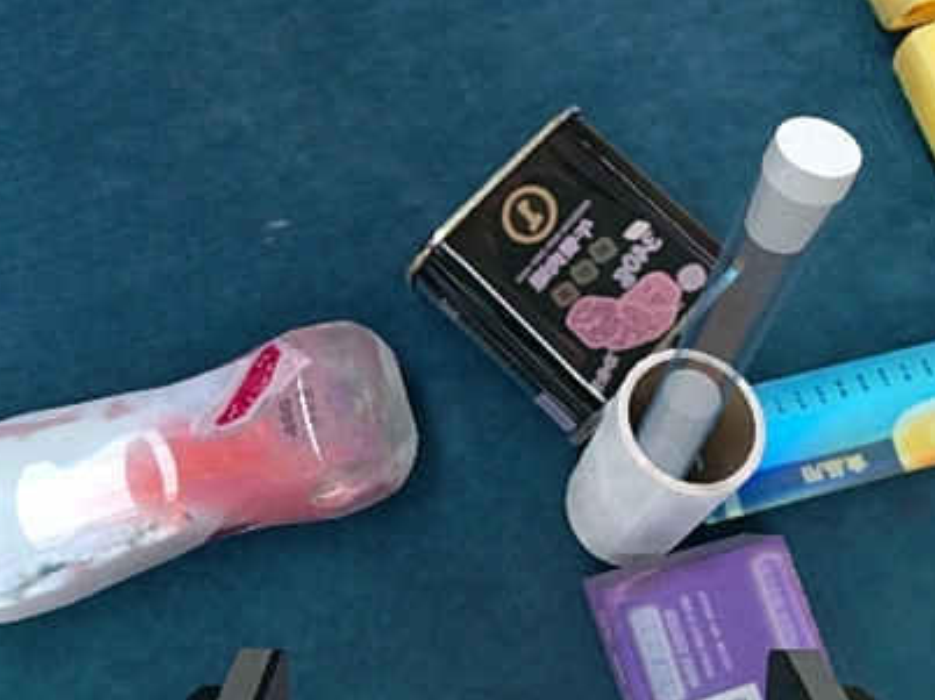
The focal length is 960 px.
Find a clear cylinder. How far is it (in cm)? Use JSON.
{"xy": [757, 236], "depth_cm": 23.5}
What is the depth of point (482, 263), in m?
0.356
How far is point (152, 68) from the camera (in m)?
0.426
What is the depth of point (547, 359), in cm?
34.8
